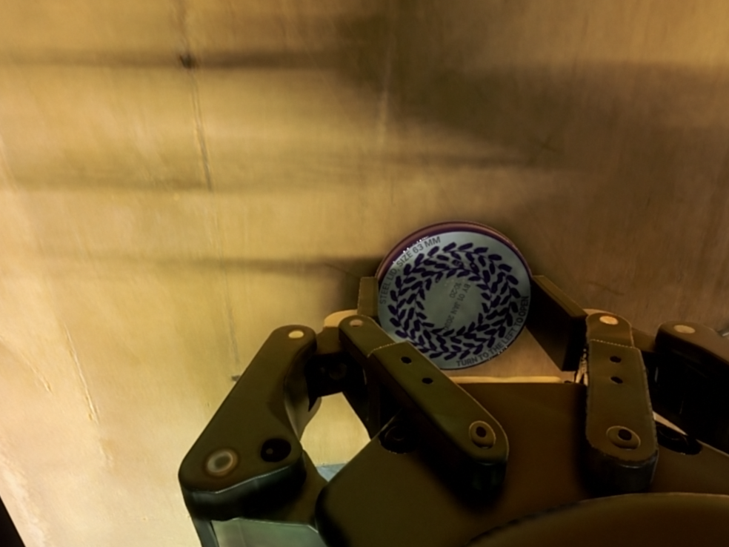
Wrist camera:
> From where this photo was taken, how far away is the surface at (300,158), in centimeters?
14.7 cm, roughly.
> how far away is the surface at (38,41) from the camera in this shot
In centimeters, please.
I'd estimate 13.4 cm.
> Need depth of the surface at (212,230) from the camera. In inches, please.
Close to 6.2 in.
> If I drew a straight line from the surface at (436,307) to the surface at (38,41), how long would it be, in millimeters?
It's about 175 mm.
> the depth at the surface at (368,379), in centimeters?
10.4 cm.
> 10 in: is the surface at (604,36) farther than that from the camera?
No.
